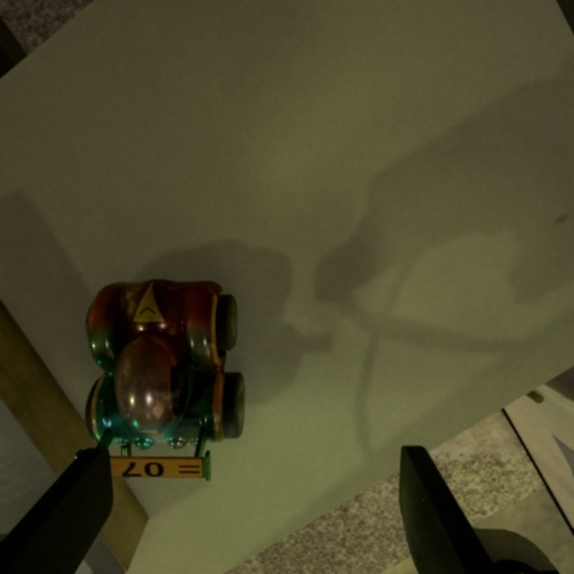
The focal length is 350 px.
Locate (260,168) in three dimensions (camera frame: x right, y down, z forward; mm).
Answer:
(-12, -53, 159)

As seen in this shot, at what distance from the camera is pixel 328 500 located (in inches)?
7.40

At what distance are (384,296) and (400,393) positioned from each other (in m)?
0.05

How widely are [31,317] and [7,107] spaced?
95 mm

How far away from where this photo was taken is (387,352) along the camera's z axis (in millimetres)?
174

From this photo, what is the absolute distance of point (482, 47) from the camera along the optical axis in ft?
0.49

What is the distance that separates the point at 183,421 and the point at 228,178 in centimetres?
10.6

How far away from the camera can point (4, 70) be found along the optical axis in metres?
0.29

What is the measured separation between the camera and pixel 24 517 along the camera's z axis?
78mm

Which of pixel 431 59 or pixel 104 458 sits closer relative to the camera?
pixel 104 458

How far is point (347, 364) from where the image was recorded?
175 mm

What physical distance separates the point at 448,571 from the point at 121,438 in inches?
4.97

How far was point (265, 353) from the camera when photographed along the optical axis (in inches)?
6.86

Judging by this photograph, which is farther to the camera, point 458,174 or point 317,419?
point 317,419

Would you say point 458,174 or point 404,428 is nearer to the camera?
point 458,174

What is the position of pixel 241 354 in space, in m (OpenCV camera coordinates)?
(-0.022, 0.033, 0.174)

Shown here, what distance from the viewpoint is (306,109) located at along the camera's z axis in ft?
0.51

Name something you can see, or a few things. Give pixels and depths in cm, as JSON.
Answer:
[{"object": "toy car", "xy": [145, 361], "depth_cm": 12.9}]
